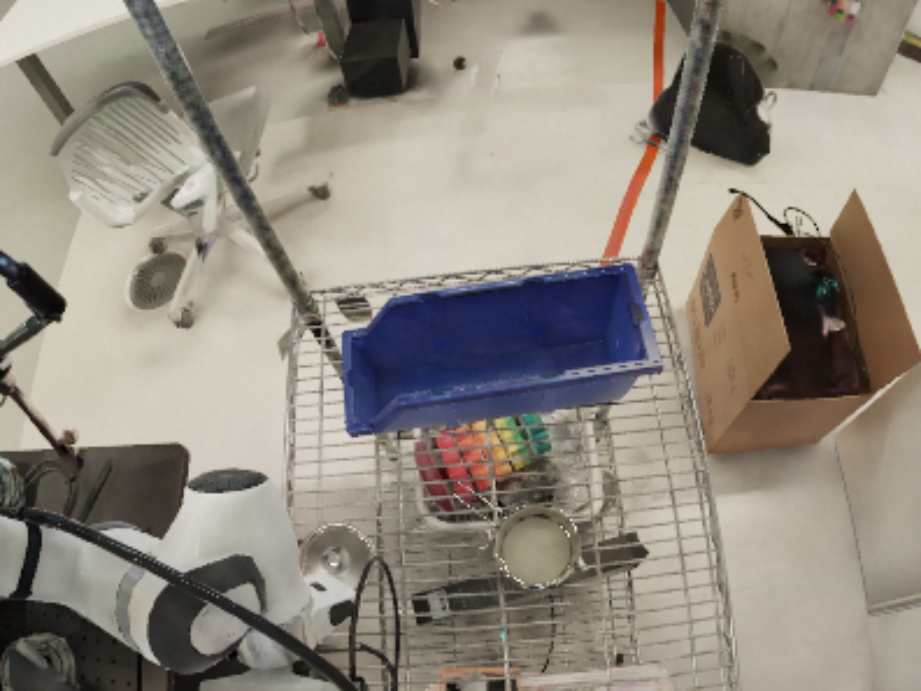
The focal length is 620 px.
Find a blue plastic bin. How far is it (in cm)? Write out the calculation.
Position in the image: (398, 350)
Opposite edges: (341, 372), (653, 328)
Size in pixels = sqrt((653 - 341)^2 + (372 - 328)^2) = 315 px
Actual size: about 37.1 cm
Distance = focal length * actual size / size in pixels = 620 * 37.1 / 315 = 73.0 cm
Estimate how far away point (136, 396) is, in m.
1.70
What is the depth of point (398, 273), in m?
1.76
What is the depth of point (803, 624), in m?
1.24
